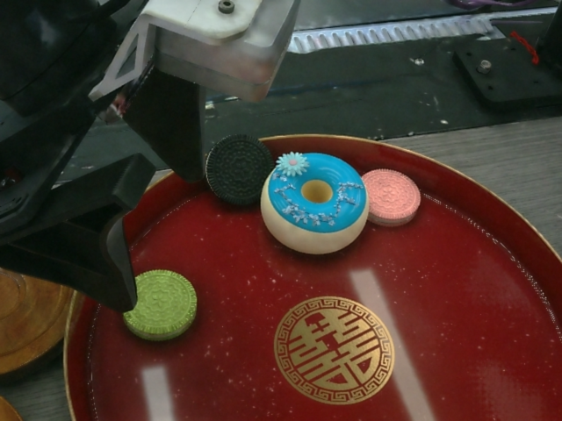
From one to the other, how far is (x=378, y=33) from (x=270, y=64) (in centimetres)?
41.4

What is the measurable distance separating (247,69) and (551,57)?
0.426 m

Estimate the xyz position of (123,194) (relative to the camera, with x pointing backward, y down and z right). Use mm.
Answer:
(-271, -6, -55)

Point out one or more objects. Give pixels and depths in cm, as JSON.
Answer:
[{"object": "pink round cookie", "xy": [381, 184], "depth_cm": 52.3}, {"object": "blue donut", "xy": [304, 176], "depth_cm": 49.3}, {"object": "green round cookie", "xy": [170, 292], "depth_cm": 45.5}]

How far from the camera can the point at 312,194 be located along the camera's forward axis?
1.654 feet

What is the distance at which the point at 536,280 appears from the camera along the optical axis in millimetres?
494

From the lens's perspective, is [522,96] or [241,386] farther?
[522,96]

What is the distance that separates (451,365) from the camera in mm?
453

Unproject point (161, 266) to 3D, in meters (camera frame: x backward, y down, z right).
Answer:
(-0.478, 0.034, -0.074)

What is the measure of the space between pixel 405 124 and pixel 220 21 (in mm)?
348

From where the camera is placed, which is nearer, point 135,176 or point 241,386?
point 135,176

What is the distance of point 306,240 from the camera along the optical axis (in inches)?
18.68

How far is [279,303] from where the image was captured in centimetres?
46.9

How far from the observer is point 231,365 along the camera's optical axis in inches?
17.32

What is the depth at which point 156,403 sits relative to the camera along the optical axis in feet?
1.383

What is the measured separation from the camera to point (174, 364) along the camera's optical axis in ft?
1.433

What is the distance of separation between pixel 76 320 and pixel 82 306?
0.010 m
